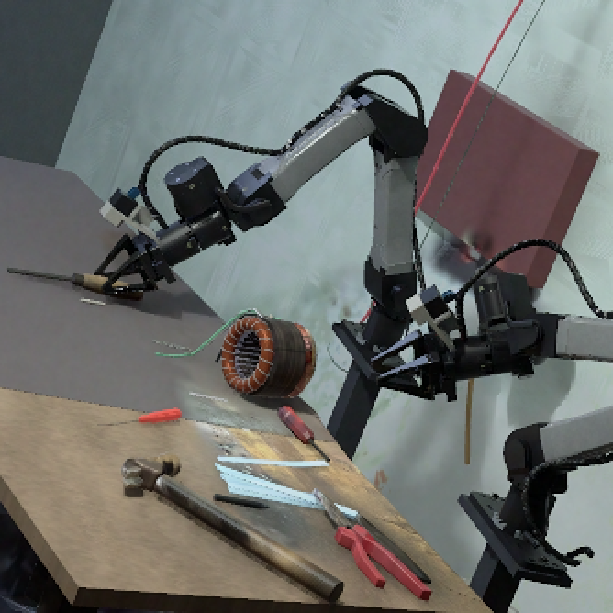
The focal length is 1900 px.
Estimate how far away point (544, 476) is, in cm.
249.1
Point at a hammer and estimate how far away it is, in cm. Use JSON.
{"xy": [290, 562], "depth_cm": 209.8}
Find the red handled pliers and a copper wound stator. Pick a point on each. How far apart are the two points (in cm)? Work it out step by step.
Red handled pliers: pixel (347, 538), depth ≈ 224.6 cm
Copper wound stator: pixel (279, 351), depth ≈ 258.0 cm
Difference across the image ≈ 23.7 cm
Depth difference = 258.0 - 224.6 = 33.4 cm
Straight-line distance = √(difference across the image² + depth difference²) = √(23.7² + 33.4²) = 41.0 cm
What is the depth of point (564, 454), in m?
2.424
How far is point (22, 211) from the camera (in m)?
3.034
